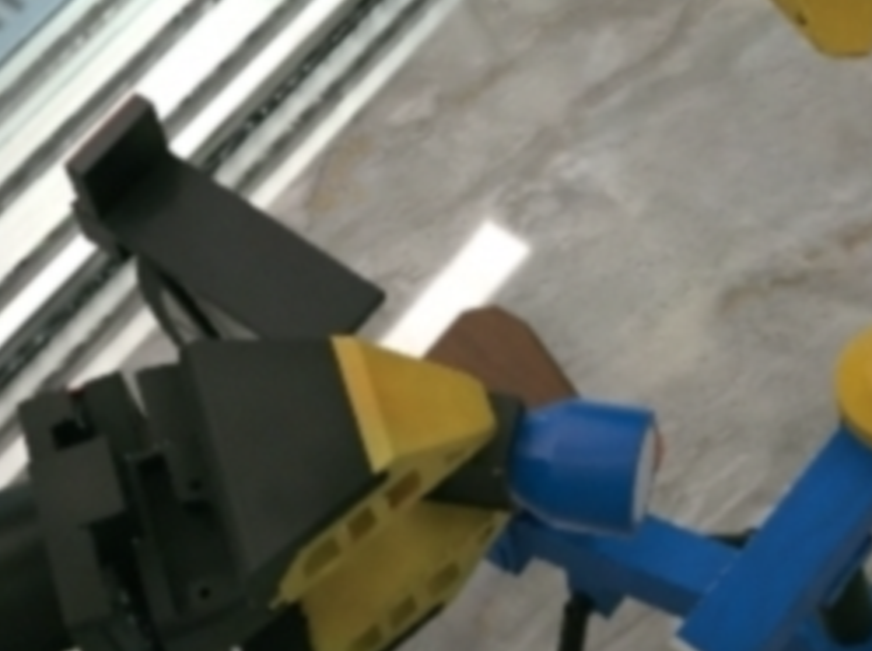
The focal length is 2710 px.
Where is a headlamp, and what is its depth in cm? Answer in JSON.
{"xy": [527, 456], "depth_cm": 62.3}
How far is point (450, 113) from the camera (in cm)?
104.4
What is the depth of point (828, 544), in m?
0.708
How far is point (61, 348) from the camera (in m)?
1.009
